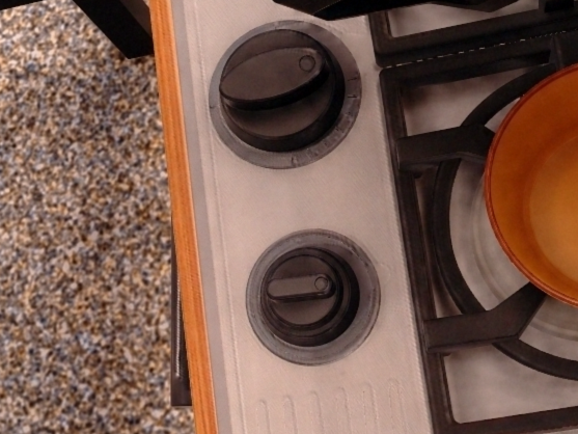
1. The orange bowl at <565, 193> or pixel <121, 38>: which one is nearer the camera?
the orange bowl at <565, 193>
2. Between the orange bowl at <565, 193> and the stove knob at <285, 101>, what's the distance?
0.105 m
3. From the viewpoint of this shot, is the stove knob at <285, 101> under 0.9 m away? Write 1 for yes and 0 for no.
1
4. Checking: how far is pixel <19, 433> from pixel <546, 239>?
0.724 m
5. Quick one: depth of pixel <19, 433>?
0.990 m
